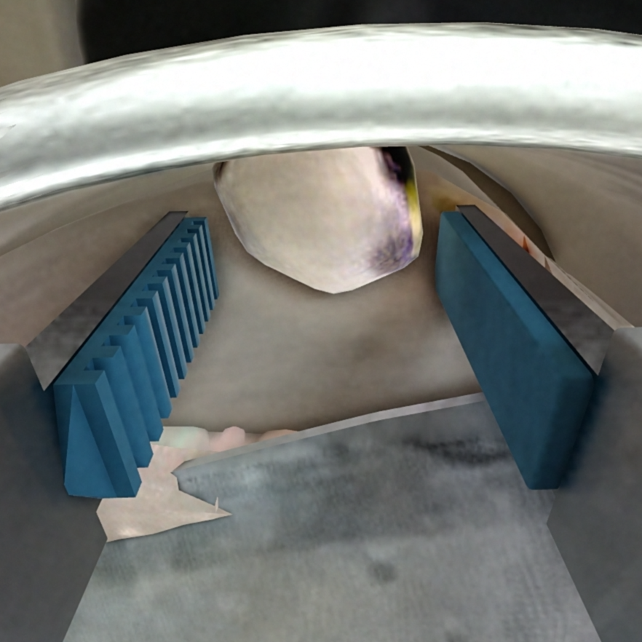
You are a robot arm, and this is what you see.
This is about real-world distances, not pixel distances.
Prompt: Can you measure pixel <604, 2> to pixel <556, 568>? Round it. Write numbers in words.
Response: Twenty-six centimetres

Prompt: what is distance of pixel <333, 194> to the camera
Round it. Write numbers in words.
Response: Seven centimetres

Prompt: If I'm looking through this camera, how far away is pixel <374, 159>? Round it. Write numbers in words.
Response: Seven centimetres

